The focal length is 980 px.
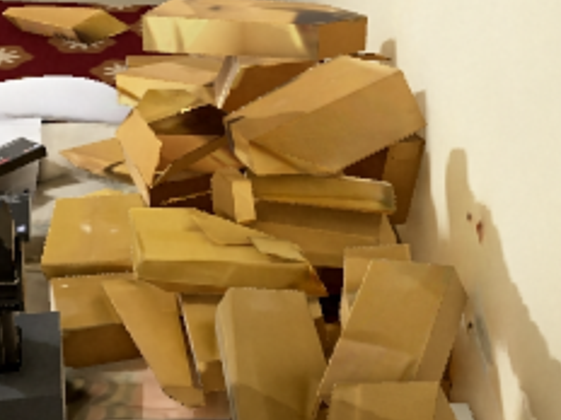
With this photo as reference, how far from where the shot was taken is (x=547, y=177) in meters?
0.874

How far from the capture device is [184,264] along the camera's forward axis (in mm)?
1105

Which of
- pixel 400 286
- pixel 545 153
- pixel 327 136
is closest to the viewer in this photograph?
pixel 545 153

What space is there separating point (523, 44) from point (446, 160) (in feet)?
0.947

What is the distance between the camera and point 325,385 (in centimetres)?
93.3

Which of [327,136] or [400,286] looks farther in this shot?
[327,136]

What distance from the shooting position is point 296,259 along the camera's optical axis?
1.128m

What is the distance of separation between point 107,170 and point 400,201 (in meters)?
0.492

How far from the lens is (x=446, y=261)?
1.206 meters

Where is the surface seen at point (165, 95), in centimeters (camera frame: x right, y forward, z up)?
(-15.7, 136.2, 15.7)

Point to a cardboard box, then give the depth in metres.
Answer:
[240, 206], 1.193 metres

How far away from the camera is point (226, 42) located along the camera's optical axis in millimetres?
1453

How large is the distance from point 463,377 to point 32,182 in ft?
2.547

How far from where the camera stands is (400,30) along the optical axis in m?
1.462

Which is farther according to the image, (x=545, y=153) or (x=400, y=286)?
(x=400, y=286)

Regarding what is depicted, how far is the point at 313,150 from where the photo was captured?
1.222m

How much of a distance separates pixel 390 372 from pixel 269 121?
0.401 m

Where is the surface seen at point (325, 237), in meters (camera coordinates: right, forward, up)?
(0.057, 1.237, -0.035)
